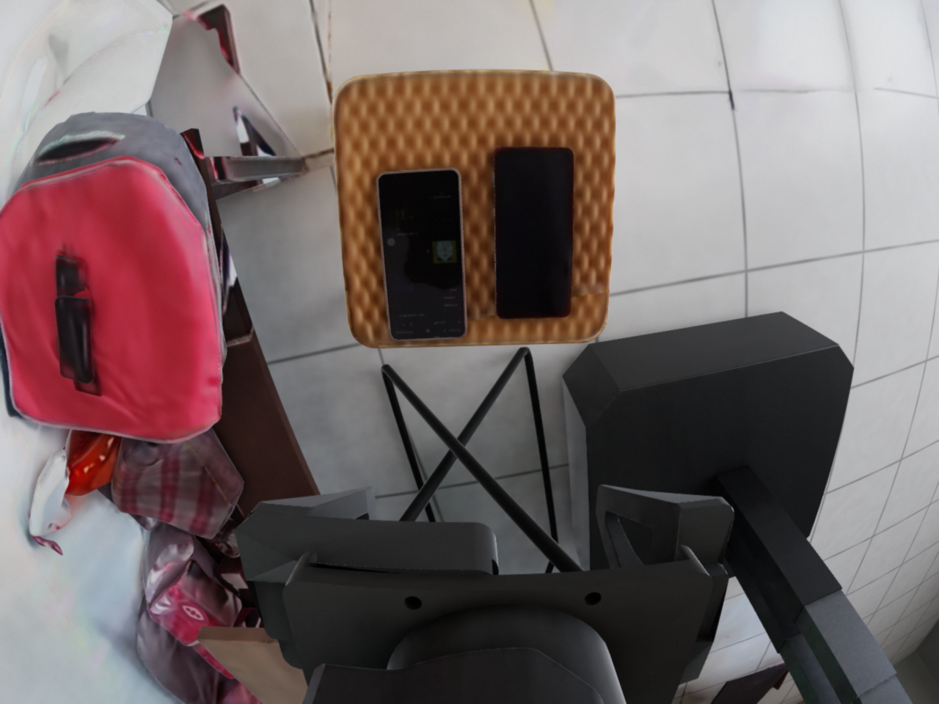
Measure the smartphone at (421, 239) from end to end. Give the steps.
Physical span ≈ 16.7 cm
Opposite edges: (417, 169), (427, 340)
Apparent span = √((427 − 417)² + (340 − 169)²) = 171 px
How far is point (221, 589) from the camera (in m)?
0.597
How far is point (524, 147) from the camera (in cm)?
40.5
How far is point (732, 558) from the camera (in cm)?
75.8
